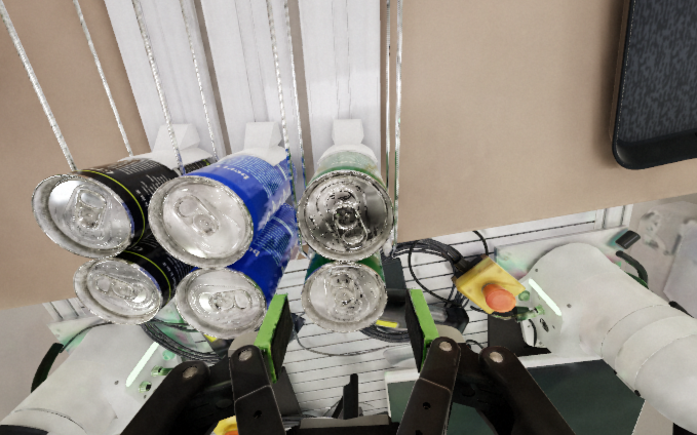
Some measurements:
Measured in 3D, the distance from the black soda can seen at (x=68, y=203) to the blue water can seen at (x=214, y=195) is 9.3 cm.
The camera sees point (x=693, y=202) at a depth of 121.0 cm.
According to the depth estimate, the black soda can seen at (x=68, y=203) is 16.7 cm from the camera.
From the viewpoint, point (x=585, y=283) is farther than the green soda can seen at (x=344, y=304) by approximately 21.1 cm.
